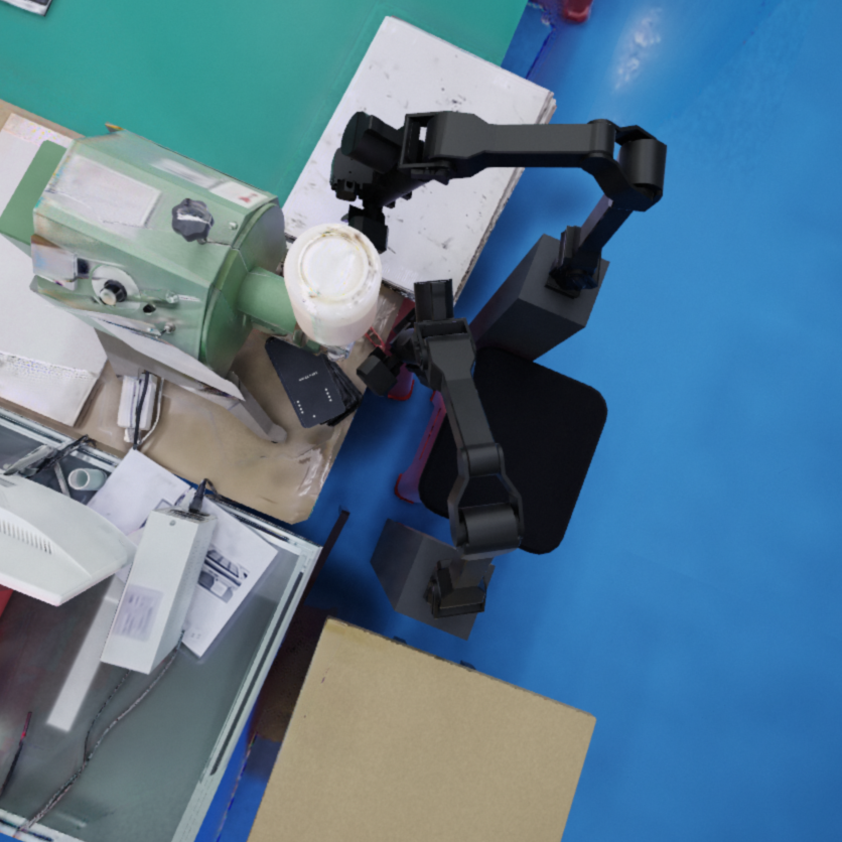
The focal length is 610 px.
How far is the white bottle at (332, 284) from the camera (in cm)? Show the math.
True size ≈ 9.7 cm
Edge pixels: (285, 284), (380, 284)
Size in the image = 380 - 285 = 95 px
Depth = focal length · true size / size in the image = 610 · 9.7 / 95 = 62.3 cm
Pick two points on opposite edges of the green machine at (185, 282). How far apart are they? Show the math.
True size ≈ 49.5 cm
Edge pixels: (7, 204), (349, 354)
Size in the image = √((349 - 7)² + (354 - 204)²) = 373 px
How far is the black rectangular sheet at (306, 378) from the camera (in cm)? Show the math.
True size ≈ 7.0 cm
Edge pixels: (287, 387), (327, 369)
Size in the image = √((327 - 287)² + (387 - 369)²) = 44 px
Depth = focal length · true size / size in the image = 610 · 7.0 / 44 = 97.0 cm
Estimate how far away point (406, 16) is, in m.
1.21
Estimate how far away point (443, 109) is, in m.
1.13
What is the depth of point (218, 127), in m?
1.15
